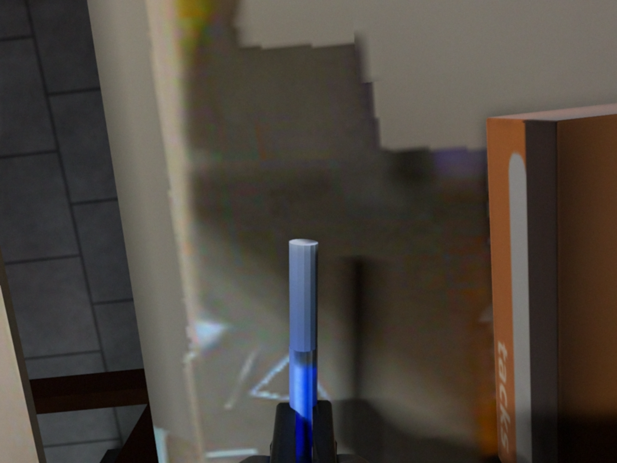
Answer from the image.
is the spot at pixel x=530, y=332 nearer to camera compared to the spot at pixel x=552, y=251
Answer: No.
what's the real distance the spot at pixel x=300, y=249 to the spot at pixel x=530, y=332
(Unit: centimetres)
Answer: 7.5
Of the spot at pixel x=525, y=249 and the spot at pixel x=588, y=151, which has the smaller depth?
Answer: spot at pixel x=588, y=151
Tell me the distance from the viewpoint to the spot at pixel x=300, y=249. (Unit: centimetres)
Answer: 16.1
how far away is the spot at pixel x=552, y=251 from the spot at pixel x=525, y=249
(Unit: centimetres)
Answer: 1.9
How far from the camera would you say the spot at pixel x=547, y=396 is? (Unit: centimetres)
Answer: 15.4
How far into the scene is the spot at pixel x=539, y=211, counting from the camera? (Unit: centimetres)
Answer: 14.5
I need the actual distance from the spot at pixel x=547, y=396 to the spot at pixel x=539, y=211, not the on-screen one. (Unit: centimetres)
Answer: 5.5
